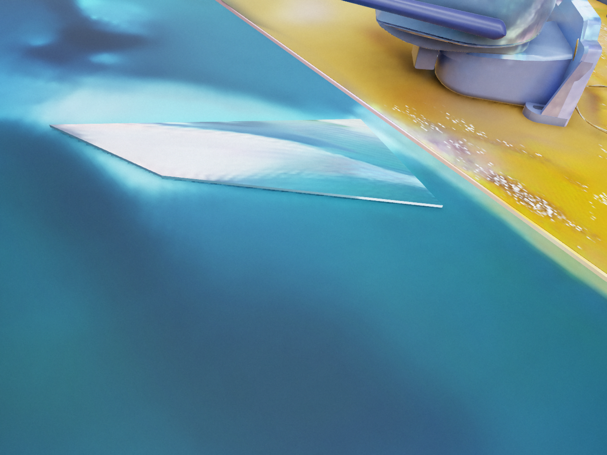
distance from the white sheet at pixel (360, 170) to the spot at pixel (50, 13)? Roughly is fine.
Roughly 12 in.
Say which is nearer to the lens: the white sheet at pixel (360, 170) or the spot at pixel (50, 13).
The white sheet at pixel (360, 170).
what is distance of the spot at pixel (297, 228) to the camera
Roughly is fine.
Roughly 12 in.
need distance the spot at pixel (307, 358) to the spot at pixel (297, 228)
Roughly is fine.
Roughly 3 in.
